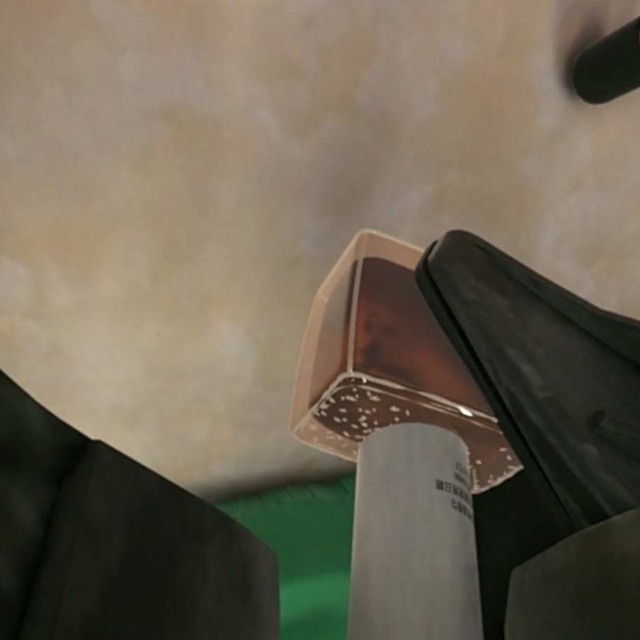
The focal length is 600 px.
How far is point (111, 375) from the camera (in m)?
0.183
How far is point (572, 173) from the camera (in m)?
0.214
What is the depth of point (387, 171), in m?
0.191
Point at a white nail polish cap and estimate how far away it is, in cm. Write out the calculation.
Location: (432, 582)
Edge pixels: (351, 567), (477, 567)
Size in pixels = 477 − 351 = 126 px
Real size ≈ 1.5 cm
Distance = focal length × real size / size in pixels = 600 × 1.5 / 126 = 7.1 cm
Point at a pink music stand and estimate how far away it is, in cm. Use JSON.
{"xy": [597, 67], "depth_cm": 18.5}
